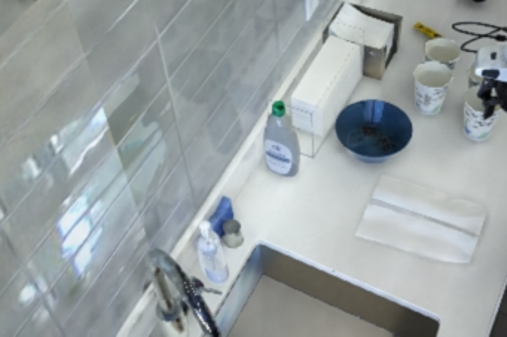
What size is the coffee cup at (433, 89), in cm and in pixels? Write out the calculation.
True size ~ 13.1 cm
Edges: (433, 60), (433, 113)
Size in the image = 113 - 60 = 53 px
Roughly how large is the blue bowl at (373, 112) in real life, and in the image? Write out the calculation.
True size ~ 15.7 cm
Edges: (350, 105), (397, 152)
Size in the image = sqrt((397 - 350)**2 + (152 - 105)**2) = 66 px
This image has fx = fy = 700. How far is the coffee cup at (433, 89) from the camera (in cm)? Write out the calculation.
Depth = focal length * true size / size in the image = 700 * 13.1 / 53 = 173.0 cm
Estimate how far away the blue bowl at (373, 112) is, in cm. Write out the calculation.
Depth = focal length * true size / size in the image = 700 * 15.7 / 66 = 166.5 cm
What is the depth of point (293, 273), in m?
1.607
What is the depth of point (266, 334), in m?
1.591
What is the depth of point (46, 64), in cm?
92.8
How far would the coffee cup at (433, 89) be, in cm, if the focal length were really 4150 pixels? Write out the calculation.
Depth = focal length * true size / size in the image = 4150 * 13.1 / 53 = 1025.8 cm
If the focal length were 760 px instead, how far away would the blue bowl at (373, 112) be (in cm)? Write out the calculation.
Depth = focal length * true size / size in the image = 760 * 15.7 / 66 = 180.8 cm
